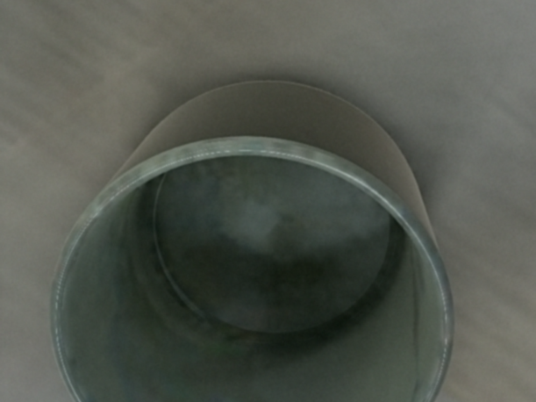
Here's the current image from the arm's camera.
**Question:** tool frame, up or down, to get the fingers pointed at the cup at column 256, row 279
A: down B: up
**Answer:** A

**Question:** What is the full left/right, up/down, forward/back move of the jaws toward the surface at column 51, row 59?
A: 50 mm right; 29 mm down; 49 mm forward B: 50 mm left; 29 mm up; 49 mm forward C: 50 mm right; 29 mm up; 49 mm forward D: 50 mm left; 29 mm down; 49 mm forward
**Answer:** B

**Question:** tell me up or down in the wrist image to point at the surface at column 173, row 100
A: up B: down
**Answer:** A

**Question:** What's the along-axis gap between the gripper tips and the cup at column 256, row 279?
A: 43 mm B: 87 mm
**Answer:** A

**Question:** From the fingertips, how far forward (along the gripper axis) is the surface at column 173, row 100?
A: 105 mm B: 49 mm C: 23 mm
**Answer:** B

